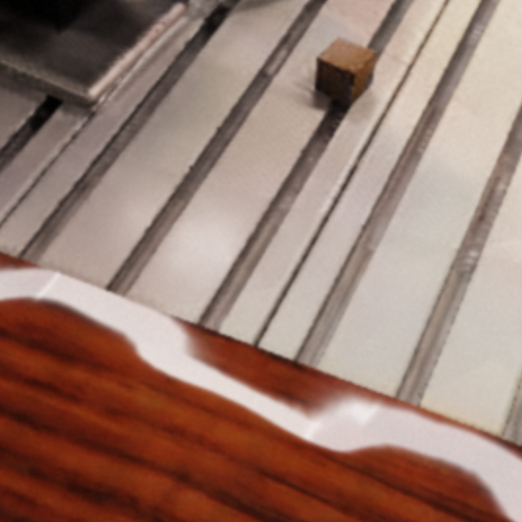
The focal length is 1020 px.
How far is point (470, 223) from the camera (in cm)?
42.8
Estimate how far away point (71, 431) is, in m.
0.36
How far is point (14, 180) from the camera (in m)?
0.43
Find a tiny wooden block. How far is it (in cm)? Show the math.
Position in the image: (341, 75)
Edges: (333, 97), (357, 43)
Apparent size = √((357 - 333)² + (97 - 43)²) = 59 px
Real size ≈ 2.7 cm
Depth = focal length · real size / apparent size = 1020 · 2.7 / 59 = 46.7 cm
